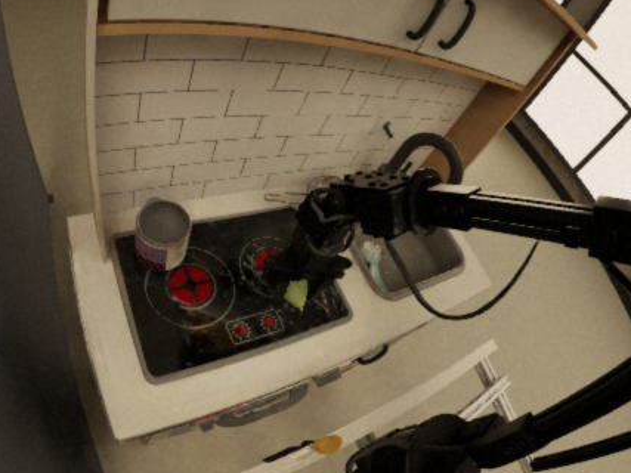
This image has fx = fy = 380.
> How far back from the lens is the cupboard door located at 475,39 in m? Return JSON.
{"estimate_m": 0.368}
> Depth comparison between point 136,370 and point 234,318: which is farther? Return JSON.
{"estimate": "point 234,318"}
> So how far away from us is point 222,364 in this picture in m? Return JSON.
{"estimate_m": 0.387}
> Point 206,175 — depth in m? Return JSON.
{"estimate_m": 0.470}
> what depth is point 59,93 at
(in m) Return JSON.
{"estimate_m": 1.348}
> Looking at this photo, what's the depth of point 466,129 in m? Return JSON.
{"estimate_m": 0.635}
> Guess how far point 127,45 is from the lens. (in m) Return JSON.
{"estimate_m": 0.265}
